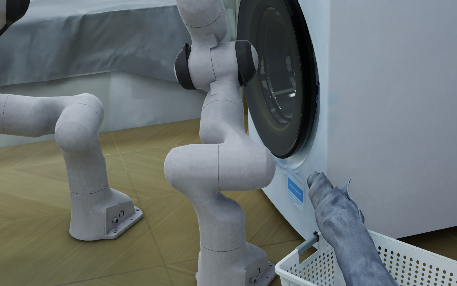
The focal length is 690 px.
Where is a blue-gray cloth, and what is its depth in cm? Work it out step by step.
Location: (368, 269)
Edge pixels: (327, 242), (364, 225)
Apparent size = √((364 - 327)² + (242 - 225)²) = 41 px
Real size ≈ 8.6 cm
Depth = focal length · real size / apparent size = 690 · 8.6 / 41 = 144.7 cm
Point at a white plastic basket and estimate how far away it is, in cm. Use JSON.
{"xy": [424, 258], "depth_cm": 147.2}
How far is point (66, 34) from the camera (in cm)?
252.0
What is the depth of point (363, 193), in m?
1.763
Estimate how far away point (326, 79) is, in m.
1.614
